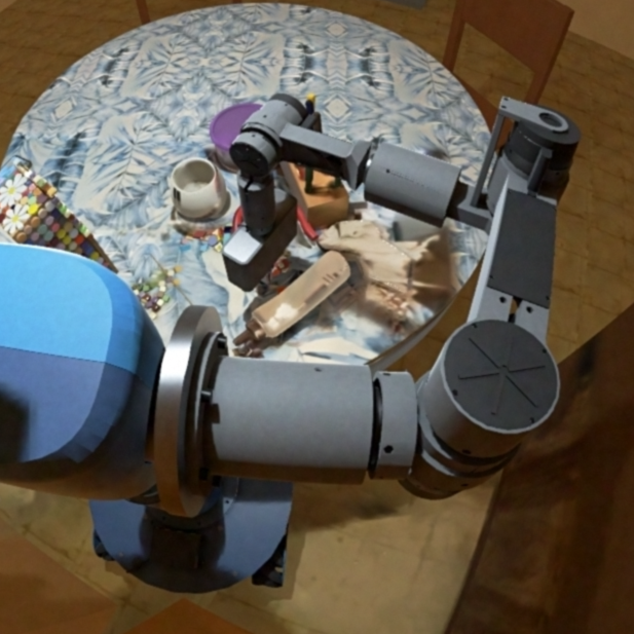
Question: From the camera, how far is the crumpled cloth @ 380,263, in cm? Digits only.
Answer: 82.9

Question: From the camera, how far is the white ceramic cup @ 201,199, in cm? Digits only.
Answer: 82.1

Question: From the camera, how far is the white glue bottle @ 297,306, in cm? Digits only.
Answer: 76.0

